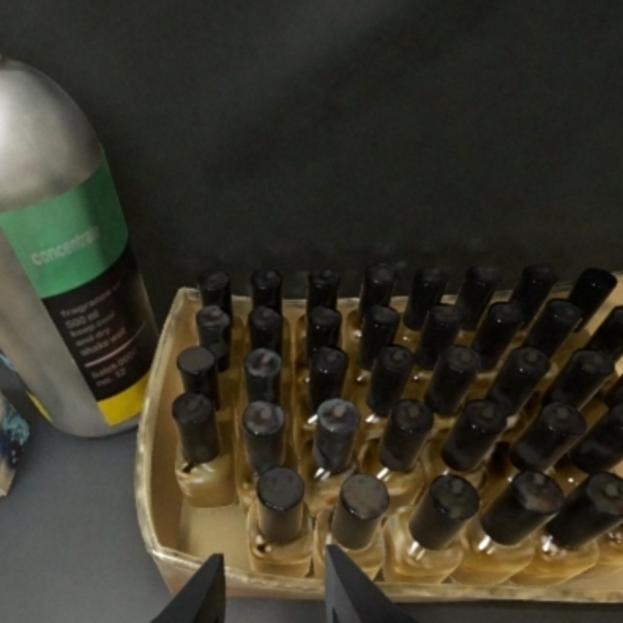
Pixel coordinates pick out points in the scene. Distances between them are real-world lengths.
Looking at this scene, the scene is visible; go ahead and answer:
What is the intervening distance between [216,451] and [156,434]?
0.100 feet

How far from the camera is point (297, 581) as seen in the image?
5.32 inches

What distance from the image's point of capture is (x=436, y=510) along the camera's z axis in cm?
12.7

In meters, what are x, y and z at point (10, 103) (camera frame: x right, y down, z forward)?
(-0.087, -0.057, 0.132)

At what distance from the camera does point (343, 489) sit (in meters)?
0.129

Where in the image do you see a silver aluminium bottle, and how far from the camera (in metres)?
[33, 231], 0.139 metres

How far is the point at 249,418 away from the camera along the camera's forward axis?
0.148 metres

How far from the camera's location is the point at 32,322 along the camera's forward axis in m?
0.156

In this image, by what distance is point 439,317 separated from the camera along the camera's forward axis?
0.194m

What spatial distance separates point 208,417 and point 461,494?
0.288ft

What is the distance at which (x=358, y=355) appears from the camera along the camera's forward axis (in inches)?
8.11

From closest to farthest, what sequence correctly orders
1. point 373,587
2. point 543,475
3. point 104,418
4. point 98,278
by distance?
1. point 373,587
2. point 543,475
3. point 98,278
4. point 104,418

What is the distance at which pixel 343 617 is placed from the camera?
74mm

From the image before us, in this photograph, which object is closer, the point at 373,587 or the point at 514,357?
the point at 373,587

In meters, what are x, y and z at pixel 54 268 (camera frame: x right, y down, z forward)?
(-0.089, -0.013, 0.148)

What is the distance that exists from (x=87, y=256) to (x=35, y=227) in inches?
0.79

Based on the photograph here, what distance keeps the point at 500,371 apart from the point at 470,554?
74 mm

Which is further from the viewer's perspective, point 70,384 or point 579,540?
point 70,384
